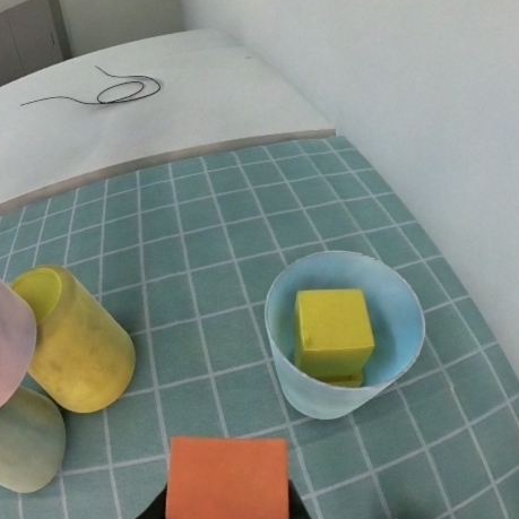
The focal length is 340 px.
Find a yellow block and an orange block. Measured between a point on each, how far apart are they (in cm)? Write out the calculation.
Yellow block: at (332, 346), depth ≈ 15.3 cm
Orange block: at (248, 482), depth ≈ 8.7 cm
Gap across the image ≈ 4.7 cm
Depth gap = 15.3 - 8.7 = 6.6 cm
Straight-line distance = √(gap across the image² + depth gap²) = √(4.7² + 6.6²) = 8.1 cm
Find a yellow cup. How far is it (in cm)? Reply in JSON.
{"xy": [94, 369], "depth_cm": 18.4}
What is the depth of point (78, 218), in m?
0.323
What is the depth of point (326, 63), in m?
0.388
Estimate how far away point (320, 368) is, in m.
0.169
